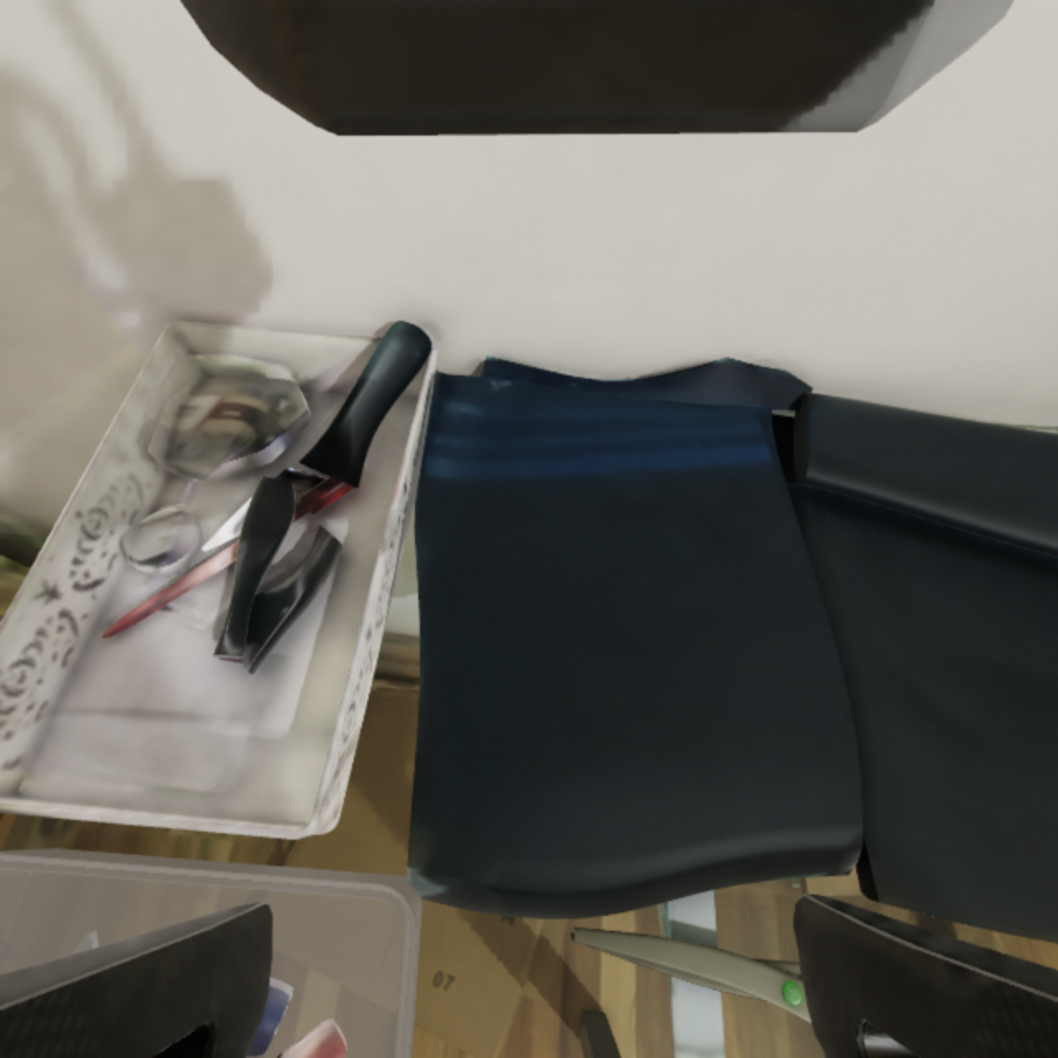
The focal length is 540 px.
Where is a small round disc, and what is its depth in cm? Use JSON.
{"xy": [171, 529], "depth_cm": 30.2}
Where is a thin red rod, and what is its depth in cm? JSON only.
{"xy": [138, 612], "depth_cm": 28.1}
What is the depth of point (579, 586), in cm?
27.6
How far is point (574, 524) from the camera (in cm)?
29.2
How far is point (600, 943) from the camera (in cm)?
22.7
